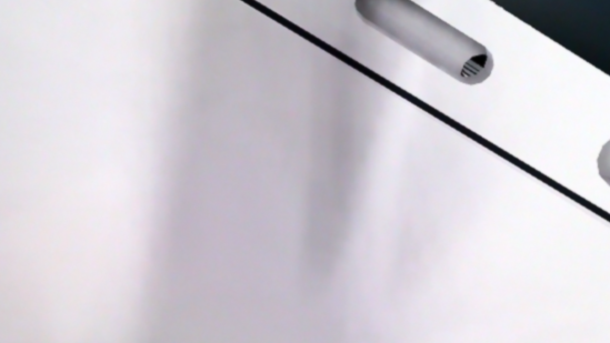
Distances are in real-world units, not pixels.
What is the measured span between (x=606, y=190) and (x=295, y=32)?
0.046 m

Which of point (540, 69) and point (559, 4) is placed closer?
point (540, 69)

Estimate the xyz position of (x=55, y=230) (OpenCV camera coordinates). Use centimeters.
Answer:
(-3.5, 0.8, 12.3)

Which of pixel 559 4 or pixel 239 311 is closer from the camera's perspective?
pixel 239 311

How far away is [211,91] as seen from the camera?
0.379 ft

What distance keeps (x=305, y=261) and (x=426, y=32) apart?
0.116 ft

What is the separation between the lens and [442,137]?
0.381 feet

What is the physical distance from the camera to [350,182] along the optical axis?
0.118 meters

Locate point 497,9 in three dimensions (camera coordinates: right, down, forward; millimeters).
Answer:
(24, -20, 111)

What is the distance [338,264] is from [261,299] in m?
0.012

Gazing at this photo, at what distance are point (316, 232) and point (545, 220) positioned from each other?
0.031m

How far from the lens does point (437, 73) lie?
0.114m

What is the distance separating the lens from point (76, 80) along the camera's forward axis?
116mm

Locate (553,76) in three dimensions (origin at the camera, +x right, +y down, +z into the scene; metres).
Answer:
(0.032, -0.012, 0.113)

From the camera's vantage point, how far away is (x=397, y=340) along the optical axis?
4.92 inches

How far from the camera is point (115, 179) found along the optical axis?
0.120m

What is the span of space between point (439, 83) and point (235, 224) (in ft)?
0.110

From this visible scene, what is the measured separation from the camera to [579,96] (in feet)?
0.373

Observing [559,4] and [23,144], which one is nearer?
[23,144]

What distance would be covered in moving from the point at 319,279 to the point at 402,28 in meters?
0.036

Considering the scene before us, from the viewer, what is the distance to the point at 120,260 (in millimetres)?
123
